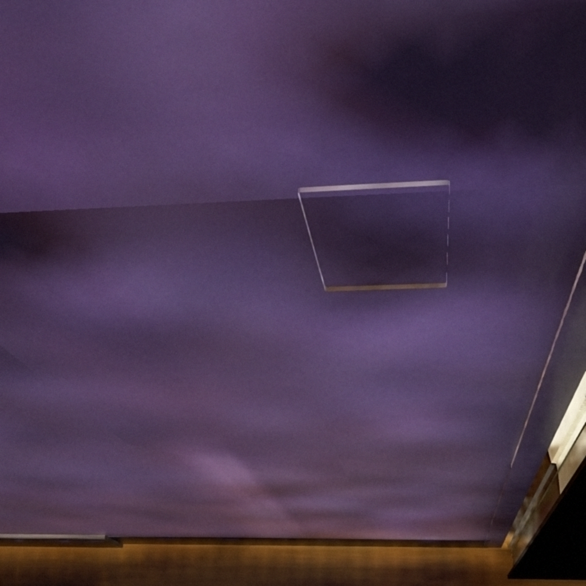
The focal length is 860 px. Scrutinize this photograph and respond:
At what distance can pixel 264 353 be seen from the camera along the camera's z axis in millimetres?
655

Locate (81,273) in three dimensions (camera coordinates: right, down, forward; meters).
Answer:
(-0.132, -0.012, 0.534)

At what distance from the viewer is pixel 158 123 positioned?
0.386 m

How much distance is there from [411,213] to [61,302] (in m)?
0.256

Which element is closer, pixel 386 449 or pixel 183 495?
pixel 386 449

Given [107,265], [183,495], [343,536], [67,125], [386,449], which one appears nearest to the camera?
[67,125]

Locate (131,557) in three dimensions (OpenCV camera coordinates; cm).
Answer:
(-30.7, 50.1, 162.7)

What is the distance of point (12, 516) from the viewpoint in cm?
139.4

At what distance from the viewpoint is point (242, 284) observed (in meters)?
0.541

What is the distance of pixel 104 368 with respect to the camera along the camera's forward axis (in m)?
0.699

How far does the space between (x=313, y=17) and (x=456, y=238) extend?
19.0 centimetres

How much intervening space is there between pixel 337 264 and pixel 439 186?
0.102 metres

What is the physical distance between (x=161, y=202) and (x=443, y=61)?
17.5 cm

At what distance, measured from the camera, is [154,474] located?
1067 millimetres

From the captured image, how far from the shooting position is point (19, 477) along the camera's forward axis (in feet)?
3.641

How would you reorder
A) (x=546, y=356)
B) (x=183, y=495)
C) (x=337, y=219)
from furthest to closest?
(x=183, y=495)
(x=546, y=356)
(x=337, y=219)

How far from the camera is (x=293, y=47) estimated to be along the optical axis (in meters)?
0.336

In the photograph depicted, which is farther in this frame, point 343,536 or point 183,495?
point 343,536

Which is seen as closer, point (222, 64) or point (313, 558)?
point (222, 64)

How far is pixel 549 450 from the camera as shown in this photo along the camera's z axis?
94.8 centimetres

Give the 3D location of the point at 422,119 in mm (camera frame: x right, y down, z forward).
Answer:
(57, -76, 377)

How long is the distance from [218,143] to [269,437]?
1.745ft

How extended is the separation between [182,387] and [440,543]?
36.09 inches
